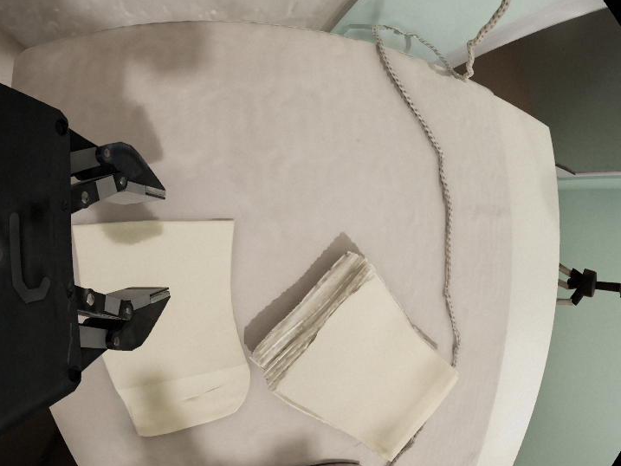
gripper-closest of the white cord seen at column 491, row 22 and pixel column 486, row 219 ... white cord seen at column 491, row 22
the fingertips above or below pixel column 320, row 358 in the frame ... above
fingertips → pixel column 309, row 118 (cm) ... 17.3
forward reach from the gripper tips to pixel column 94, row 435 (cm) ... 1.8
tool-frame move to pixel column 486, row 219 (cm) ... 32.2 right, 3.4 up, 20.4 forward
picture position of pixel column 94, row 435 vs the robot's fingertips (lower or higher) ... lower
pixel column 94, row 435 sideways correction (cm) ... 9.7 left
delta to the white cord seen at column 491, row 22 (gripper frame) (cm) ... 23.2 right, 17.3 up, 1.3 forward
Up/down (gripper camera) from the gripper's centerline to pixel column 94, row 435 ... down
